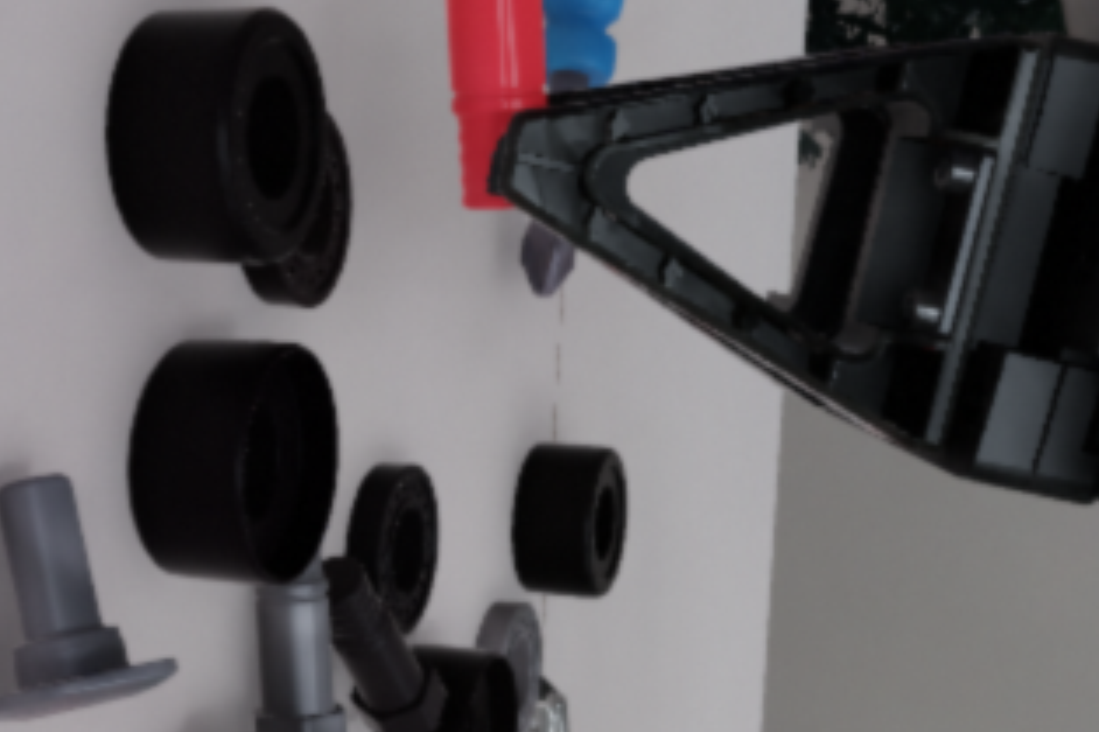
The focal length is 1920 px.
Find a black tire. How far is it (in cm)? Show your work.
Position in the image: (236, 127)
Edges: (217, 7), (217, 262)
Span in the image = 262 - 7 = 255 px
Real span ≈ 4.4 cm
Depth = focal length · real span / span in the image = 1920 · 4.4 / 255 = 33.1 cm
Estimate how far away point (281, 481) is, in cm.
36.9
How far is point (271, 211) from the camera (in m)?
0.342
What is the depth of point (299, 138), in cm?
35.1
